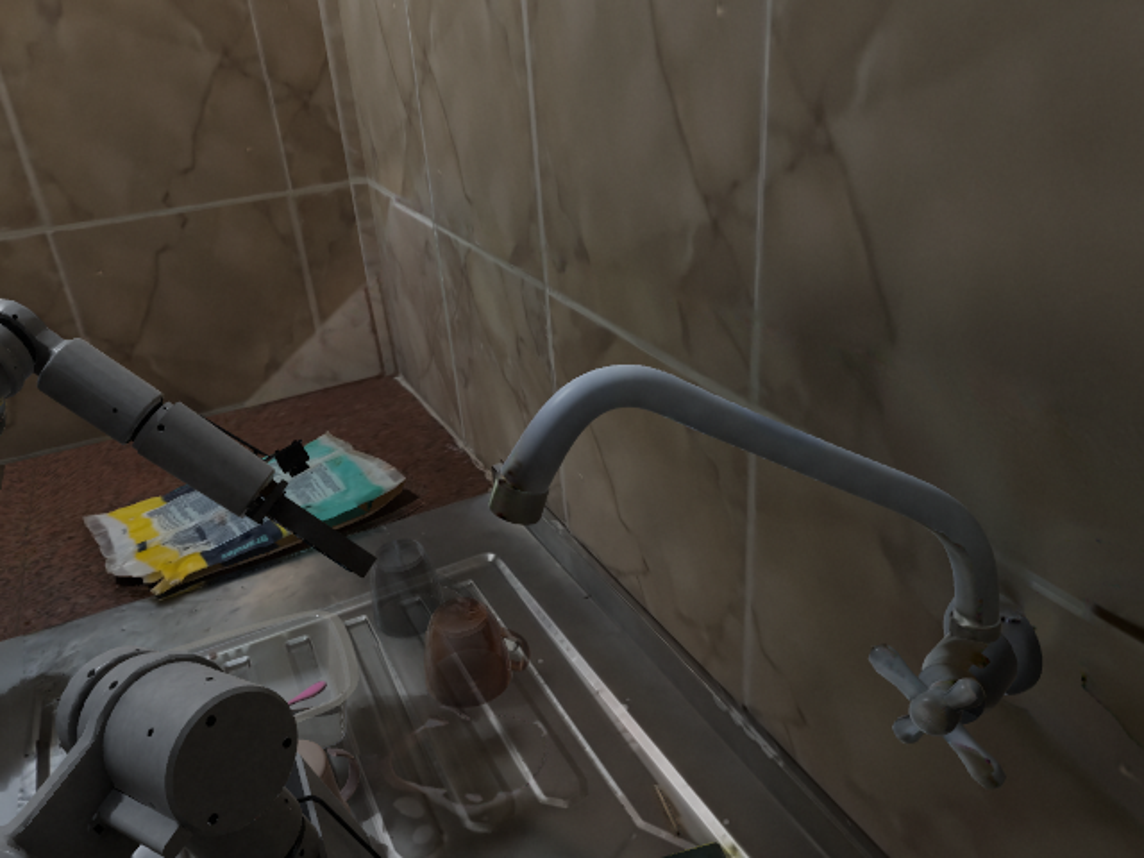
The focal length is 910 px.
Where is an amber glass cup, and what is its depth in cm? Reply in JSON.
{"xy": [476, 678], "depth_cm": 86.9}
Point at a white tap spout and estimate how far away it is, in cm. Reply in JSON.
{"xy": [866, 476], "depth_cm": 42.1}
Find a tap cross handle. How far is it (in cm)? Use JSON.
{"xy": [985, 774], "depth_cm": 42.0}
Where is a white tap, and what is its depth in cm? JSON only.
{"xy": [1005, 655], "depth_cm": 45.9}
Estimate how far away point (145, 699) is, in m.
0.38
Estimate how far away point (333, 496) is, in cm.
116.7
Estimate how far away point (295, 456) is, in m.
0.76
